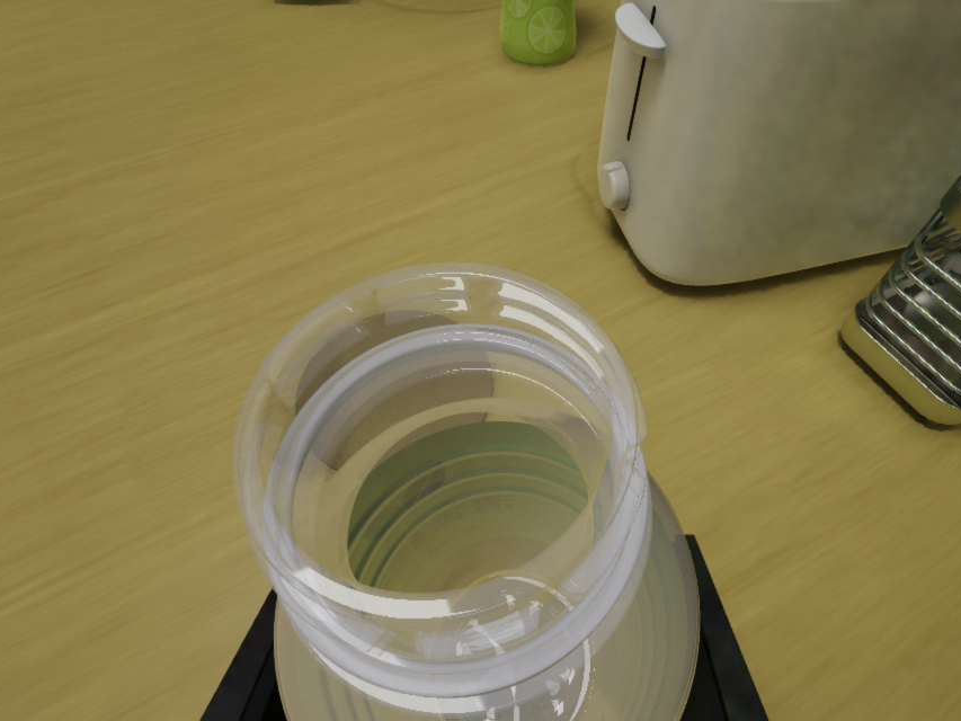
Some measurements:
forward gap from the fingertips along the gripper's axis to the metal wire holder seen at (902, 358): 16.0 cm
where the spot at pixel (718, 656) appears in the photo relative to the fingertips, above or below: below
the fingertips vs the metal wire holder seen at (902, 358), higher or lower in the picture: lower
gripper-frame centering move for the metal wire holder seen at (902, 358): right by 20.3 cm, down by 4.0 cm
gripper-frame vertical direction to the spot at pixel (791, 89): up
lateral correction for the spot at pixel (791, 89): right by 10.8 cm
